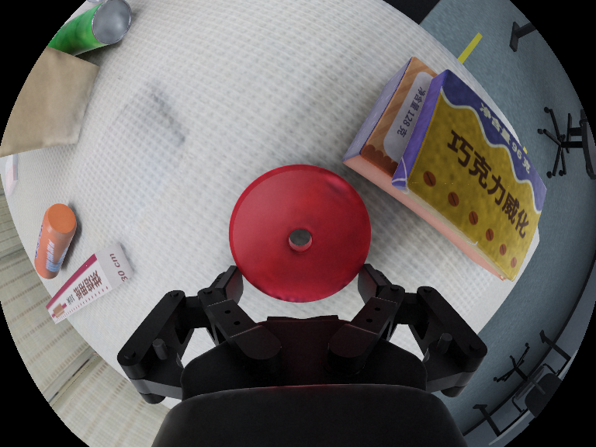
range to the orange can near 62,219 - 15 cm.
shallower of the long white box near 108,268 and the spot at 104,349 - The long white box near 108,268.
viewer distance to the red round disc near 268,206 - 13 cm.
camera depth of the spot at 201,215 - 17 cm.
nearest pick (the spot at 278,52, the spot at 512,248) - The spot at 512,248.
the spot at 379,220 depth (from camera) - 17 cm.
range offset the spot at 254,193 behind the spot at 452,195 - 3 cm.
